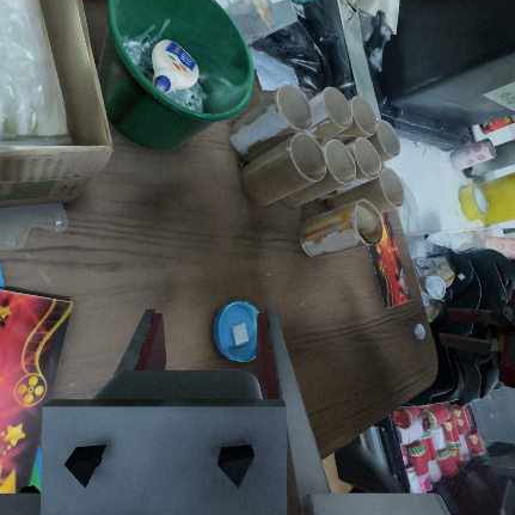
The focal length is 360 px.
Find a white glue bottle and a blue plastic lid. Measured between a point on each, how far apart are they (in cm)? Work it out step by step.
White glue bottle: pixel (167, 54), depth ≈ 37.0 cm
Blue plastic lid: pixel (244, 313), depth ≈ 43.4 cm
Gap across the image ≈ 29.1 cm
Depth gap = 43.4 - 37.0 = 6.4 cm
Distance = sqrt(gap across the image^2 + depth gap^2) = sqrt(29.1^2 + 6.4^2) = 29.8 cm
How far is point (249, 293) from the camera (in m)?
0.448
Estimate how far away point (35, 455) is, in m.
0.276
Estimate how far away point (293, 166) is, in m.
0.411
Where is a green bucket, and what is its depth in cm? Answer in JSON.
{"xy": [203, 29], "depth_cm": 40.5}
